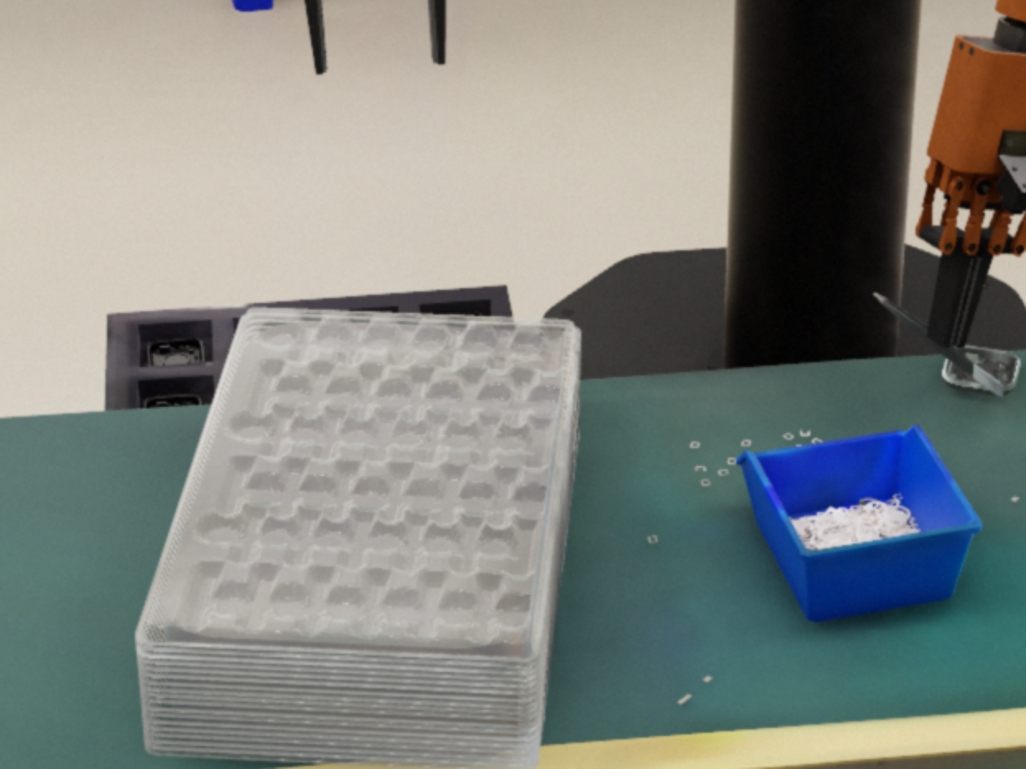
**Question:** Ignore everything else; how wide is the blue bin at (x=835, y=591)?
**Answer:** ~0.13 metres

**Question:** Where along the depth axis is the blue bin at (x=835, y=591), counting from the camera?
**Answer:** ~1.63 metres

